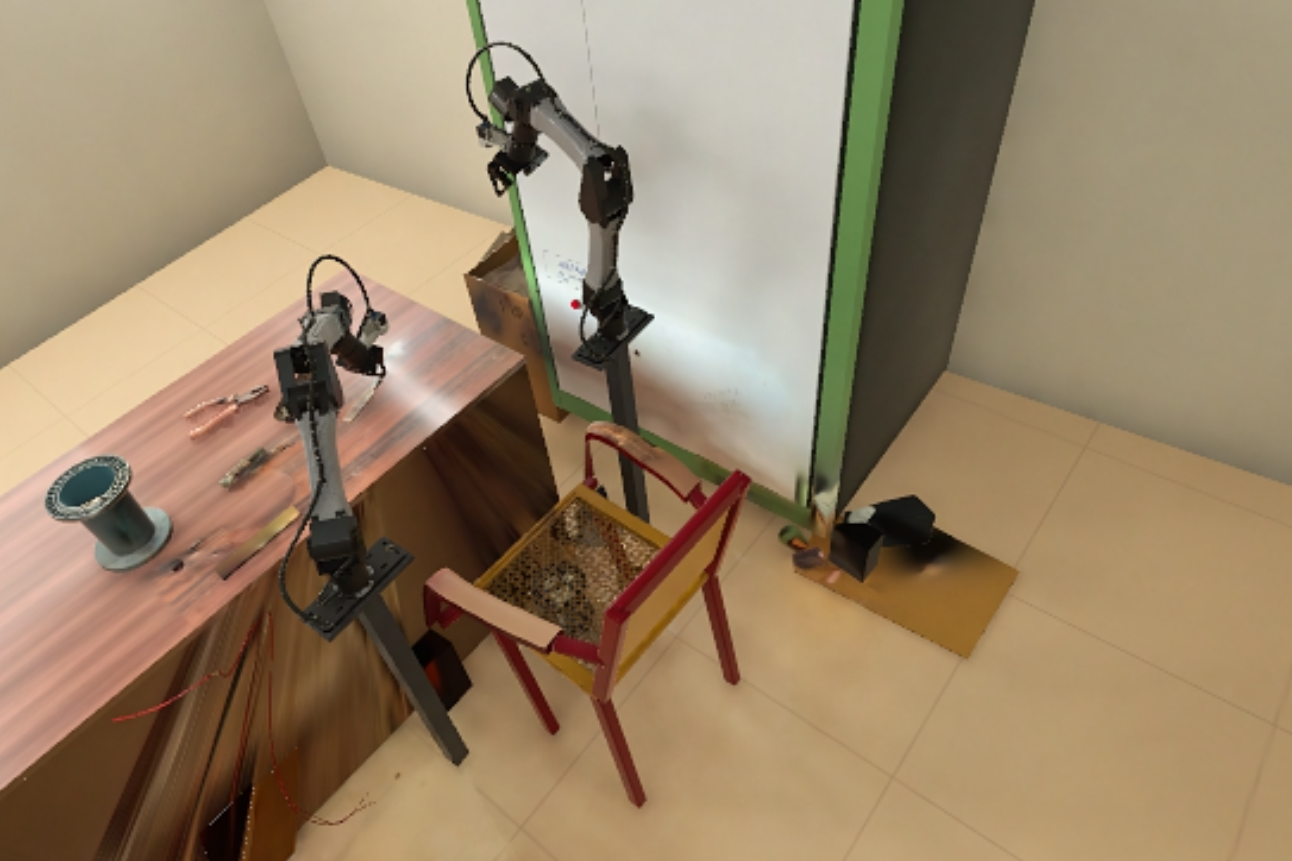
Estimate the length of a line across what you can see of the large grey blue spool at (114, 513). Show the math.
Physical size ~ 23.0 cm
Opposite edges: (69, 468), (156, 556)
Apparent size = sqrt((156 - 69)**2 + (556 - 468)**2) = 124 px
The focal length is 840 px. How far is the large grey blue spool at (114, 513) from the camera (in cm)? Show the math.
Distance = focal length * physical size / apparent size = 840 * 23.0 / 124 = 155.8 cm
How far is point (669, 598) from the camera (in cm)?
160.0
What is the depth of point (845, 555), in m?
2.236
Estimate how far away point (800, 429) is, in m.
2.045
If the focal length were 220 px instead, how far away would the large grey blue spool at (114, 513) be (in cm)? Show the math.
Distance = focal length * physical size / apparent size = 220 * 23.0 / 124 = 40.8 cm
